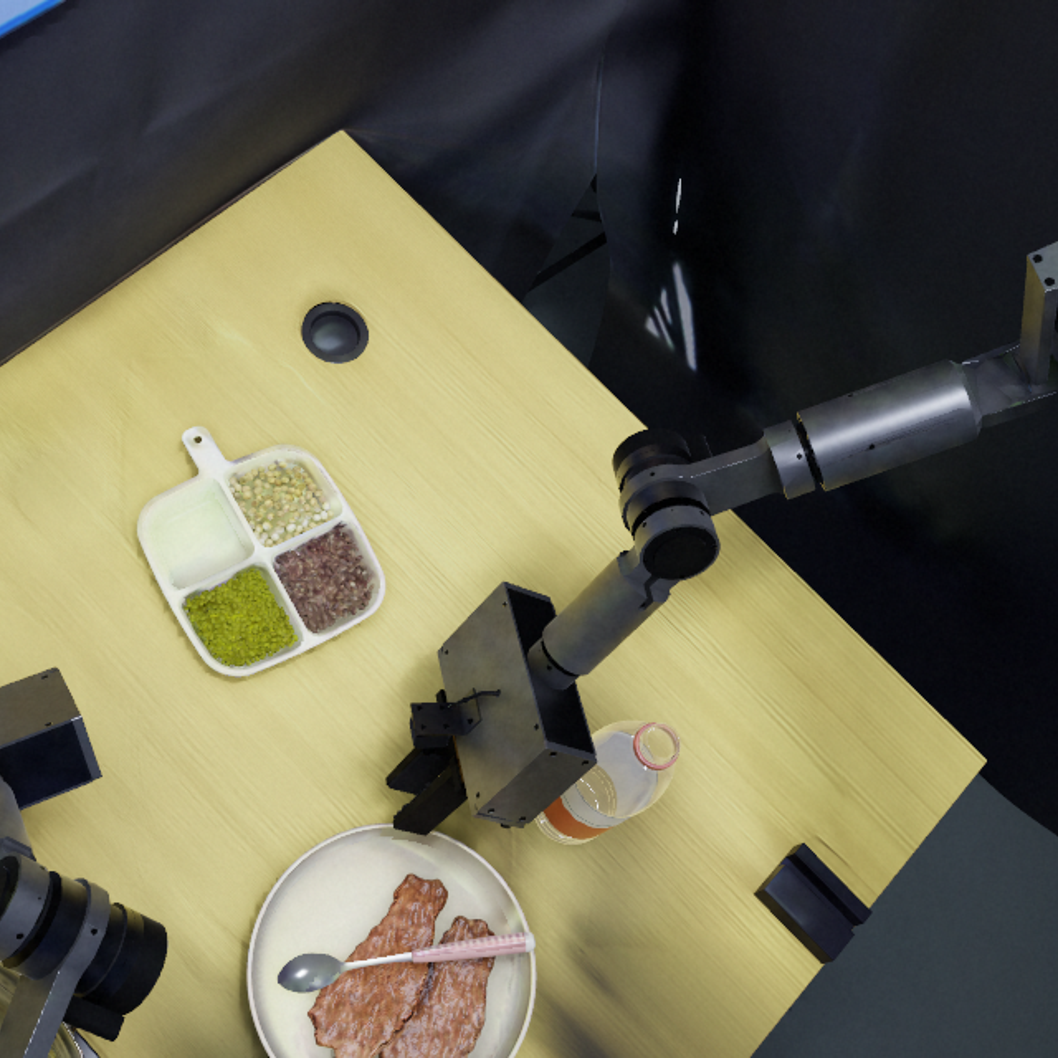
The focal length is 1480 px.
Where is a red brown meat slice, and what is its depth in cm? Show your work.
Pixel: (366, 994)
Edges: (307, 1015), (417, 1007)
Size in the image = √((417 - 307)² + (1015 - 1007)²) = 110 px
Actual size ≈ 8.0 cm
Distance from the camera = focal length × actual size / size in the image = 1480 × 8.0 / 110 = 107.6 cm
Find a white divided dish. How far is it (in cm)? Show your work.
Pixel: (219, 544)
Edges: (195, 426), (307, 649)
Size in the image = √((307 - 195)² + (649 - 426)²) = 250 px
Actual size ≈ 20.7 cm
Distance from the camera = focal length × actual size / size in the image = 1480 × 20.7 / 250 = 122.5 cm
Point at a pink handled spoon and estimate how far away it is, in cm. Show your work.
Pixel: (298, 976)
Edges: (277, 978), (527, 932)
Size in the image = √((527 - 277)² + (978 - 932)²) = 254 px
Actual size ≈ 18.6 cm
Distance from the camera = focal length × actual size / size in the image = 1480 × 18.6 / 254 = 108.4 cm
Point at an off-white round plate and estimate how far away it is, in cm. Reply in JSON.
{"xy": [366, 876], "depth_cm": 111.7}
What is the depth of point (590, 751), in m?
0.954
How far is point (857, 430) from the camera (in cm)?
89.6
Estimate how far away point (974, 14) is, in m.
1.264
